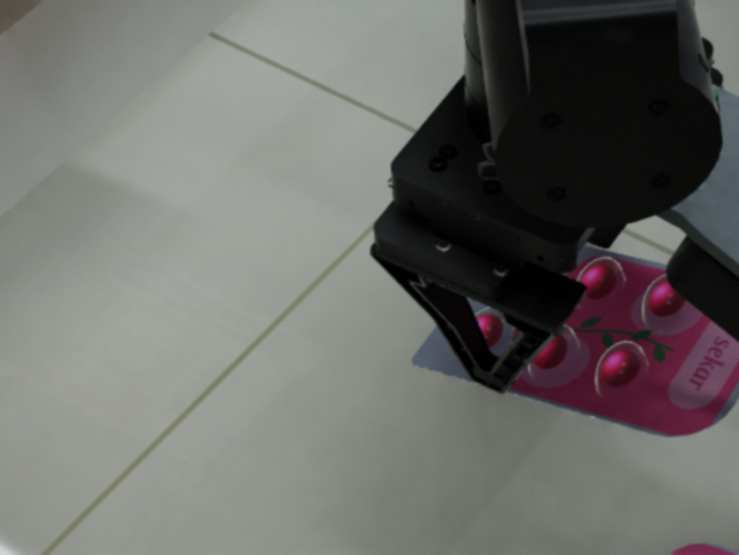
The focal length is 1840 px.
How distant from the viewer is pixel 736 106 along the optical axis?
566 millimetres

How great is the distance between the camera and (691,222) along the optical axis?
53.8cm

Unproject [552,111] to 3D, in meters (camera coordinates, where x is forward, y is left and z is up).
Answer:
(0.445, -0.044, 0.040)

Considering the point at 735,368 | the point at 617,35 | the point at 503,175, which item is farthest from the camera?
the point at 735,368

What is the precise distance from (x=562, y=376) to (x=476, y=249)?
9.0cm

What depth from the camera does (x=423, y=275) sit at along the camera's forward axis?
22.71 inches

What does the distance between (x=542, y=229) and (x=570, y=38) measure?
0.415 ft

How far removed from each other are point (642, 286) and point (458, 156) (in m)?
0.122

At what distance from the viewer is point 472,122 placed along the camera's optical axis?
1.881 feet

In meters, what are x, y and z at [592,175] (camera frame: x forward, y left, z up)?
(0.463, -0.056, 0.026)

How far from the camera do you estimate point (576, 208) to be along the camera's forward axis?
472 millimetres

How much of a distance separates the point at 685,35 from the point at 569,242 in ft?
0.344

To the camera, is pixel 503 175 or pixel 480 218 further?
pixel 480 218

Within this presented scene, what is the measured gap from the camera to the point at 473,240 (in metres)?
0.565

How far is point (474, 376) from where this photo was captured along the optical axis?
0.638 meters

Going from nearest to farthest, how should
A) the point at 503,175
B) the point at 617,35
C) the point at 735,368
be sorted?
the point at 617,35 → the point at 503,175 → the point at 735,368

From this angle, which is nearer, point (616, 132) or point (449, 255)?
point (616, 132)

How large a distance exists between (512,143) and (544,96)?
0.017 metres

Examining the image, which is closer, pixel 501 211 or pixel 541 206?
pixel 541 206

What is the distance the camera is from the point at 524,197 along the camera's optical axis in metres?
0.468

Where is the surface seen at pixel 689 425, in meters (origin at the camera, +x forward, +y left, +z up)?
(0.607, -0.105, -0.049)

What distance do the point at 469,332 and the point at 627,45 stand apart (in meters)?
0.206

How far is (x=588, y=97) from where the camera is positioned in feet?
1.450
